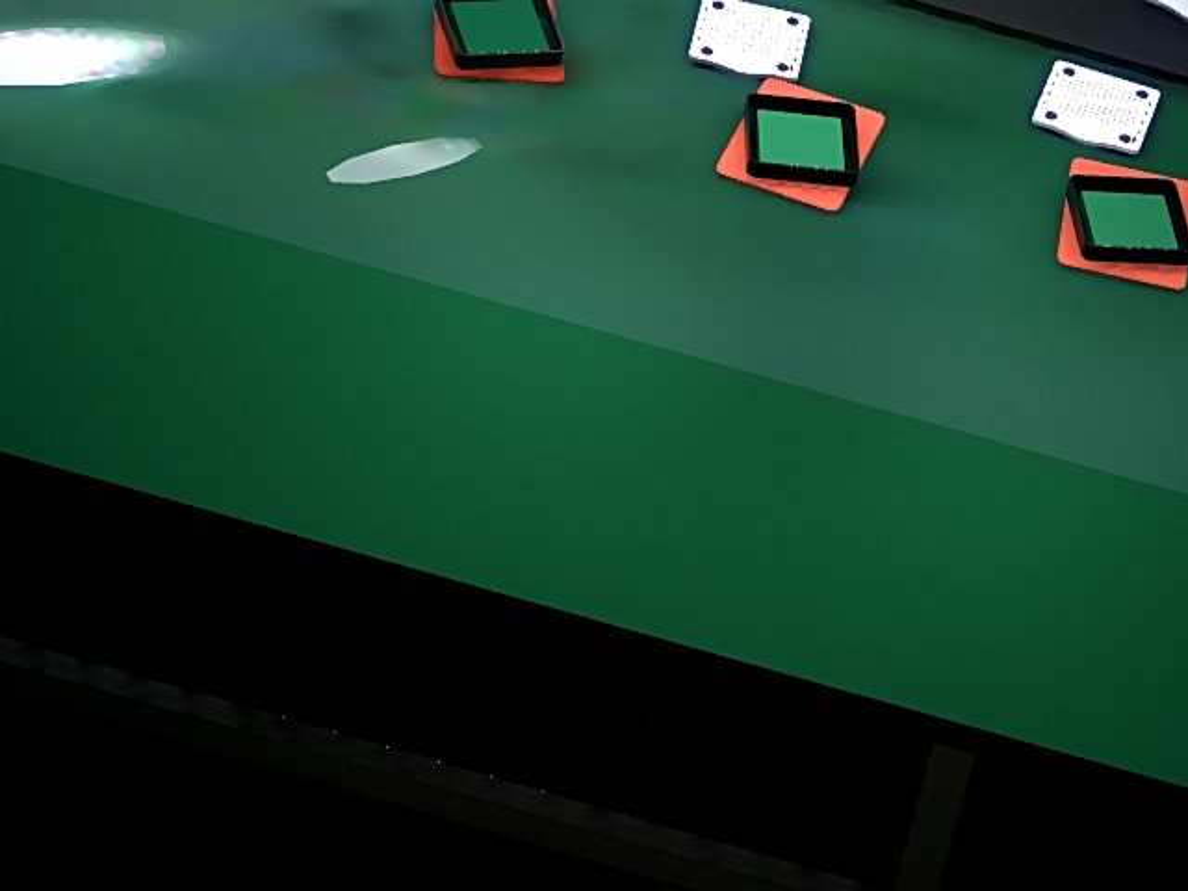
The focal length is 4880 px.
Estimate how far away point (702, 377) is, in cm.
423.5
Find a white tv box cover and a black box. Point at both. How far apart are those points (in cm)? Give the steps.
White tv box cover: pixel (1103, 108), depth: about 461.2 cm
Black box: pixel (1162, 236), depth: about 446.7 cm
Gap in the image plane: about 13.4 cm
Depth gap = 461.2 - 446.7 = 14.5 cm
Straight-line distance = sqrt(gap in the image plane^2 + depth gap^2) = sqrt(13.4^2 + 14.5^2) = 19.7 cm
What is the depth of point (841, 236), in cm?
442.6
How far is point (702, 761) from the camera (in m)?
4.922
